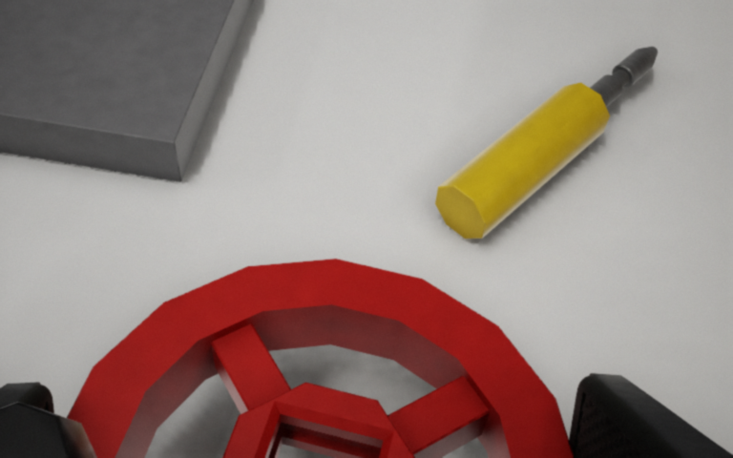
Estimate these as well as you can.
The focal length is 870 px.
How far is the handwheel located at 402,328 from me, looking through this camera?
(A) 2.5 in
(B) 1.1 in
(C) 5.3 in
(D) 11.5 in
C
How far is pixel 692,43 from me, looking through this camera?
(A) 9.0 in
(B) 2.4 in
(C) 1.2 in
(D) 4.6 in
A
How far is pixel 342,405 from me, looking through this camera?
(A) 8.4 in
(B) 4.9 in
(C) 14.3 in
B
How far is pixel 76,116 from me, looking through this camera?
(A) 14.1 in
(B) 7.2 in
B
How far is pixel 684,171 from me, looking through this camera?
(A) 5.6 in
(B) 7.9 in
B
